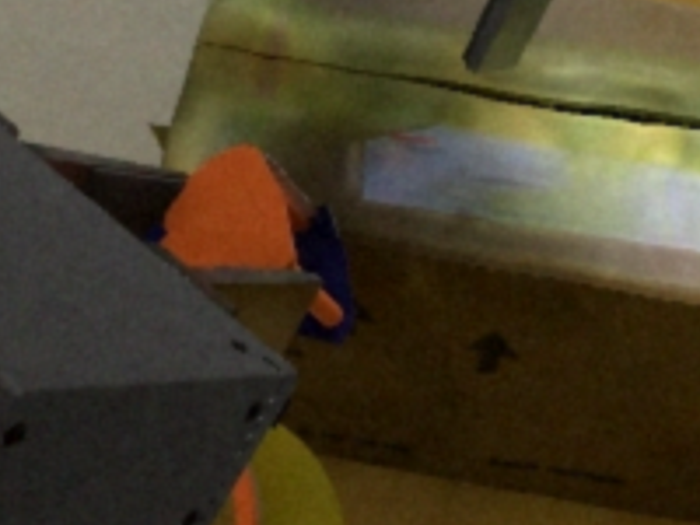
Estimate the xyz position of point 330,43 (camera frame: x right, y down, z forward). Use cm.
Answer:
(-0.7, -7.5, 51.4)

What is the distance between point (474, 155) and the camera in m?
0.493

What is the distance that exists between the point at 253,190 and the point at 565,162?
0.132 m

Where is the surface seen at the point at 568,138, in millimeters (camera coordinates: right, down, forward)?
(73, -41, 498)

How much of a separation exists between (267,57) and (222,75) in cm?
1.8

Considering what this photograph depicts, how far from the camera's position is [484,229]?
1.573 feet

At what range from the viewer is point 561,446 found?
56.6cm

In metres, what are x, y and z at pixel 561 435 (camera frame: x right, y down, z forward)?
(0.080, 0.065, 0.559)

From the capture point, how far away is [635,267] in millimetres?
476

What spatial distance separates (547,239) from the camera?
1.570 feet

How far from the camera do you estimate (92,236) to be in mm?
302

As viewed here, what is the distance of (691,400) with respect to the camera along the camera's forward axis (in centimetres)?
52.3

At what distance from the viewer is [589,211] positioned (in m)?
0.485

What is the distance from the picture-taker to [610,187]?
1.607ft
